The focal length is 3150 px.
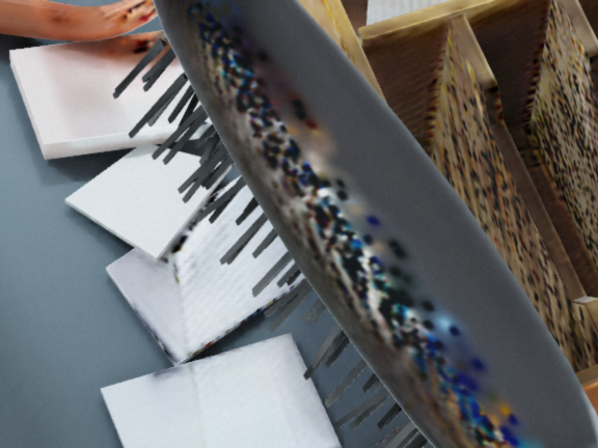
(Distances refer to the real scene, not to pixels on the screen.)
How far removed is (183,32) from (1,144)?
0.363 feet

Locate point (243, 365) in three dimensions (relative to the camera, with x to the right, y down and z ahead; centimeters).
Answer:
(-1.0, 2.7, 59.6)

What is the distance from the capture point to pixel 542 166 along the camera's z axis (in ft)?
2.030

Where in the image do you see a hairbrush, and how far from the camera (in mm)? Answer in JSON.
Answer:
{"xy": [424, 238], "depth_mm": 503}

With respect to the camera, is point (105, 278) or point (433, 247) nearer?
point (433, 247)

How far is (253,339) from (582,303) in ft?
0.258

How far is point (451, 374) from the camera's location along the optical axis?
48.8 centimetres

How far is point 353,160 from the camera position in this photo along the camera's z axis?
50.8cm

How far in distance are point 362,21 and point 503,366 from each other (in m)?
0.156

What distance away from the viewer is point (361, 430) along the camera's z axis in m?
0.593

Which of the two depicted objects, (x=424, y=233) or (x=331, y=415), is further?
(x=331, y=415)

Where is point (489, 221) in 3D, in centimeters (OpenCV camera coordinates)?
(3.6, 0.0, 59.1)

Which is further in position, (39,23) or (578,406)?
(39,23)

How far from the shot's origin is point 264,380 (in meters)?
0.595

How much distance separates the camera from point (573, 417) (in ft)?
1.618

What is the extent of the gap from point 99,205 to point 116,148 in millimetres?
14

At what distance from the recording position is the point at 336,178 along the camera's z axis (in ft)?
1.653

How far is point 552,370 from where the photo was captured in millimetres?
497
